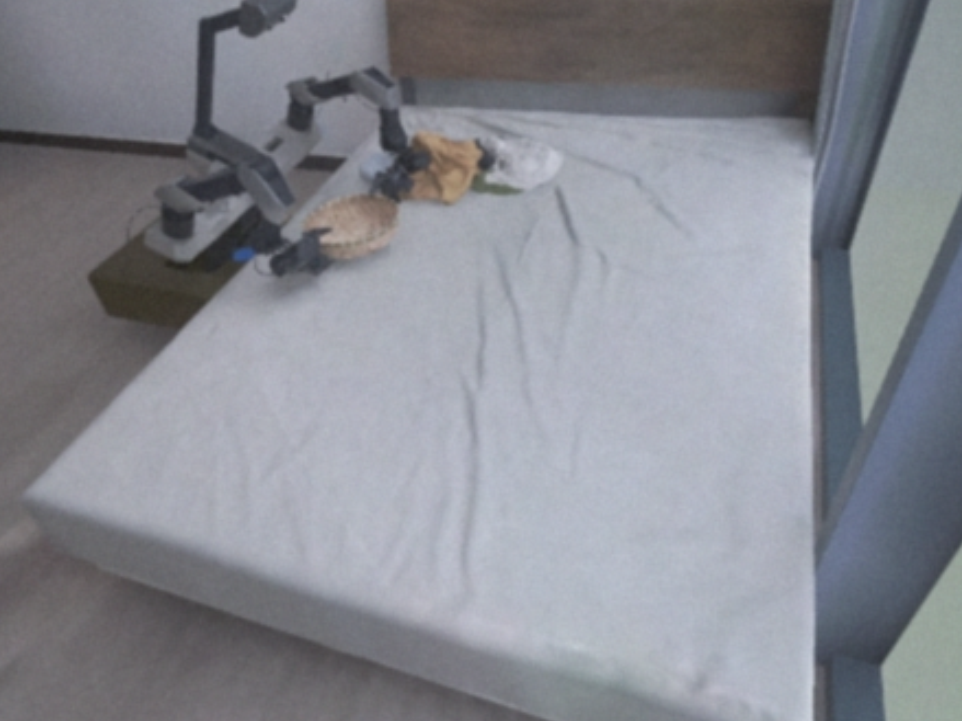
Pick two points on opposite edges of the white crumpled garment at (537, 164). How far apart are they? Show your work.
Real span ≈ 21.6 cm
Edges: (495, 164), (563, 164)
Apparent span = 563 − 495 = 68 px
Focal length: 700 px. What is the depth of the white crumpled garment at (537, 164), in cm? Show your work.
Distance from the camera = focal length × real span / apparent span = 700 × 21.6 / 68 = 222.4 cm
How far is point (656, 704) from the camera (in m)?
1.02
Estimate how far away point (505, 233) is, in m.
1.97
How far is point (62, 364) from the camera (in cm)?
238.2
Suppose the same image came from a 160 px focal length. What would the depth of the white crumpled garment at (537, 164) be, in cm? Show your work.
Distance from the camera = focal length × real span / apparent span = 160 × 21.6 / 68 = 50.8 cm
